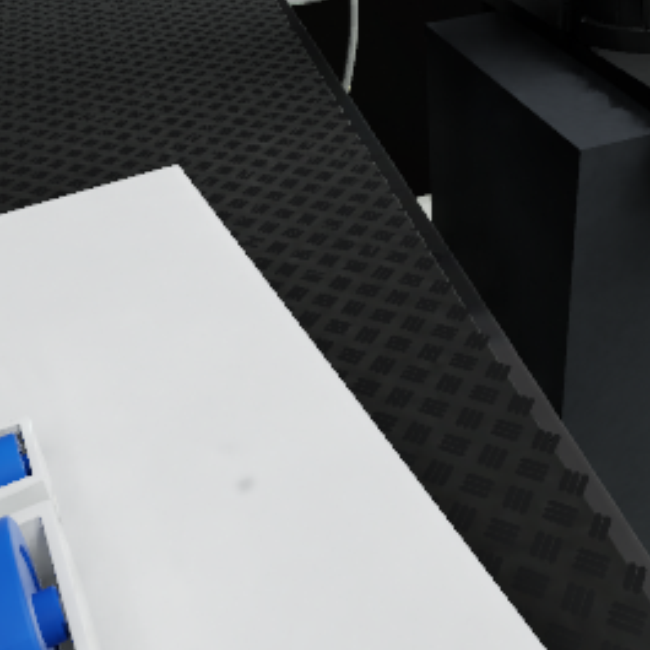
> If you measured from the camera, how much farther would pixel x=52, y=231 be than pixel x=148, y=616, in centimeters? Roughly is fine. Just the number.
10
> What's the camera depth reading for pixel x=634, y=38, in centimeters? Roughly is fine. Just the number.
32
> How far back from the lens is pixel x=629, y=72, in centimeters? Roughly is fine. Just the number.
31
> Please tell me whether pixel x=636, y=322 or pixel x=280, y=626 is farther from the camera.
pixel x=636, y=322
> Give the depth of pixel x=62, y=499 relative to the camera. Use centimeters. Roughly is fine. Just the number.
18
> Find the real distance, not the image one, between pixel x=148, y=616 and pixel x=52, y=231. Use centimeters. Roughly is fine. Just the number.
14
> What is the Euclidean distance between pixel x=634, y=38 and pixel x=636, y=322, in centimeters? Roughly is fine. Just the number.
11
